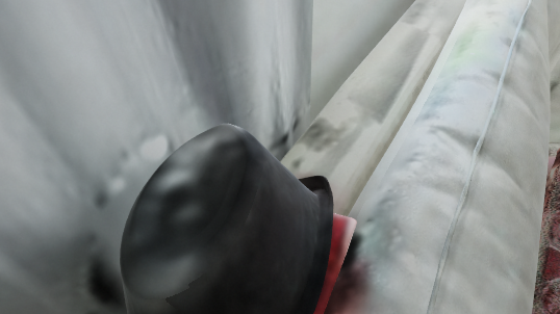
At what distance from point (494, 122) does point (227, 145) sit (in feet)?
1.09

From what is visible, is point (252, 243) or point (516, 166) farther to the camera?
point (516, 166)

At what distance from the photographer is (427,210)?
0.37 meters

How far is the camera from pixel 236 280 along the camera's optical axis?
24.8cm

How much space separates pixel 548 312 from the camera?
0.55 metres

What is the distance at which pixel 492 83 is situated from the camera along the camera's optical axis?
0.49 m

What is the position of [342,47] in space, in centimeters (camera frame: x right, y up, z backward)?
(11.3, 19.6, -70.4)

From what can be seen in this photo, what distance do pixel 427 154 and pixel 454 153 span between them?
0.03 metres

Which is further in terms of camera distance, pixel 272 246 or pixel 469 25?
pixel 469 25

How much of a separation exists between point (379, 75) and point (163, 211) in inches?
16.41

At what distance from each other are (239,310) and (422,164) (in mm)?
250

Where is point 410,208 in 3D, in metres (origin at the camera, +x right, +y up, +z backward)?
(0.124, -0.049, -0.370)

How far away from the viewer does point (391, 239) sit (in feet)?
1.14

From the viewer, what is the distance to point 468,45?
20.82 inches

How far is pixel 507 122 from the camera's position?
46.9 cm

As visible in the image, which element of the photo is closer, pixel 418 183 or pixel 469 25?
pixel 418 183

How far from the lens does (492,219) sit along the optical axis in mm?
395
